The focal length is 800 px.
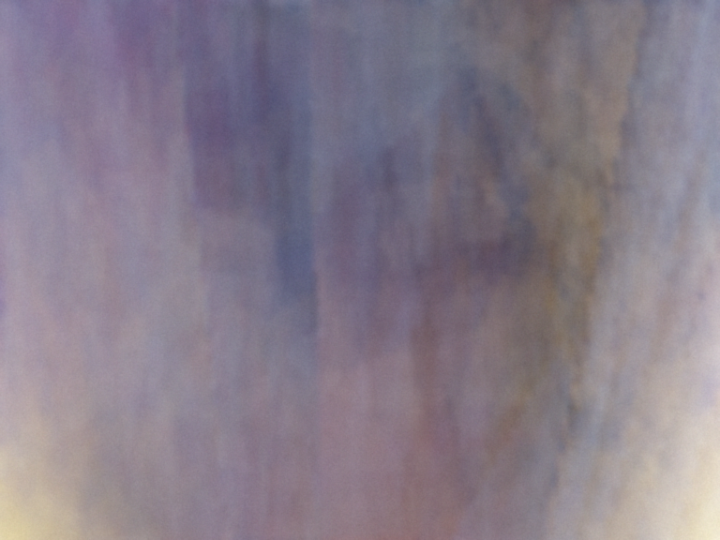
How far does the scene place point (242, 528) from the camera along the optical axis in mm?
36

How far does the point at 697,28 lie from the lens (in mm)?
26

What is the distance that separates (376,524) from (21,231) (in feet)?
0.064

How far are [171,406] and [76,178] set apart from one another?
0.034 feet

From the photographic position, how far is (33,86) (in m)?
0.027

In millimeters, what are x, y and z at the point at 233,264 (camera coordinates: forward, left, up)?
(29, 5, 0)

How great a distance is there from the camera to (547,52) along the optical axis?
0.025 meters

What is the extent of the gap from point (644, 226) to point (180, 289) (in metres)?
0.018

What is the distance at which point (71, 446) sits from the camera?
3.6 cm

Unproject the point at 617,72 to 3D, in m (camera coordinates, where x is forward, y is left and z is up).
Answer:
(0.026, -0.009, 0.007)

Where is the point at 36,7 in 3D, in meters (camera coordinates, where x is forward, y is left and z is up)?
(0.026, 0.010, 0.008)

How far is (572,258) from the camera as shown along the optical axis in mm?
30

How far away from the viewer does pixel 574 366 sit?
0.032m

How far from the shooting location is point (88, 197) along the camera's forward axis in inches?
1.14

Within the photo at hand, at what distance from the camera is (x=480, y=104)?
0.085 feet
